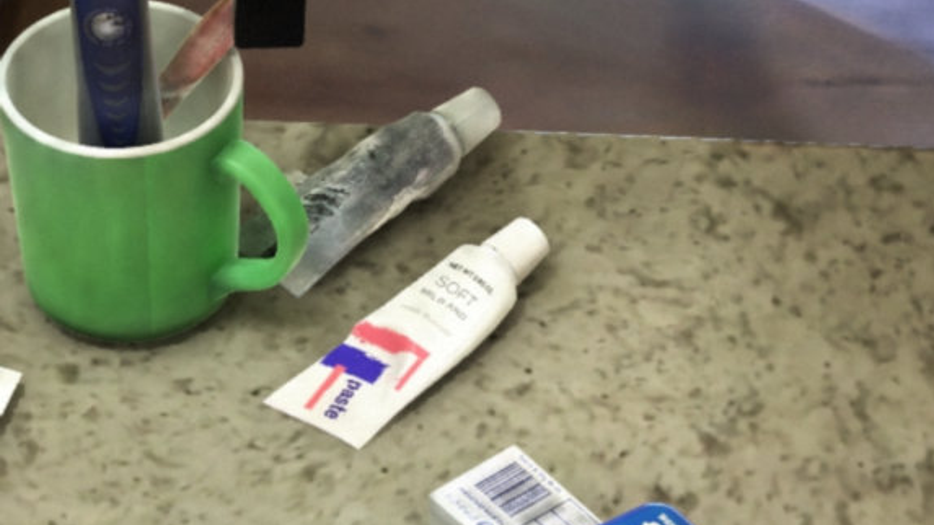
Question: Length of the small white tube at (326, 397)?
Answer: 8.3 centimeters

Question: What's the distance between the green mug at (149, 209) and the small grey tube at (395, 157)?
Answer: 11.5 centimeters

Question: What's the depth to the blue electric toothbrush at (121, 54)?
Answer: 111.7 centimeters

